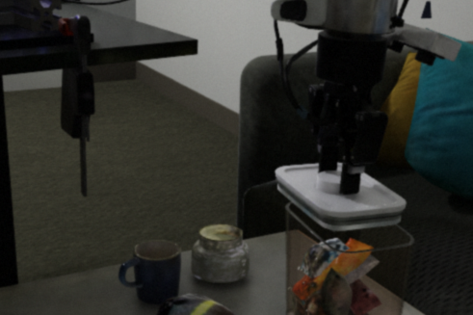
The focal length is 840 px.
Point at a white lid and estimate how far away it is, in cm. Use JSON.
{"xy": [339, 211], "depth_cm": 89.0}
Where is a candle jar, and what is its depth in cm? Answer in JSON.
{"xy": [215, 259], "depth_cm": 112.2}
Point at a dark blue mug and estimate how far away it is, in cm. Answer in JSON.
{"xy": [148, 260], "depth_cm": 105.1}
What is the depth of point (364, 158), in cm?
90.0
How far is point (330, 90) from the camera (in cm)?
94.2
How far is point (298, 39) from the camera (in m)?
2.859
